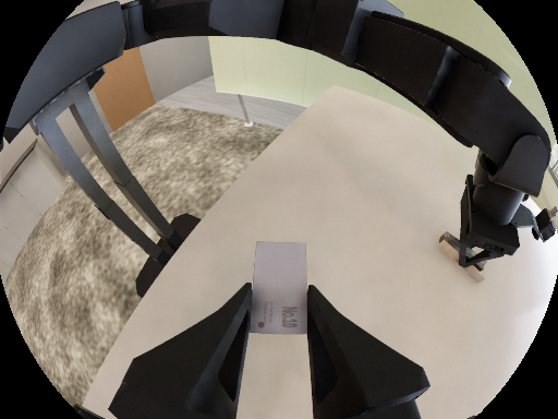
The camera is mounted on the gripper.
estimated depth of point (x=320, y=351):
7.5 centimetres
point (x=497, y=181) camera range:
8.7 centimetres
direct distance point (x=291, y=274)–point (x=101, y=129):
51.6 centimetres
point (x=266, y=32) depth:
23.8 centimetres
point (x=261, y=262) distance to camera:
10.7 centimetres
point (x=101, y=129) distance to camera:
30.1 centimetres
depth of point (x=446, y=110):
10.2 centimetres
point (x=291, y=274) camera distance:
10.3 centimetres
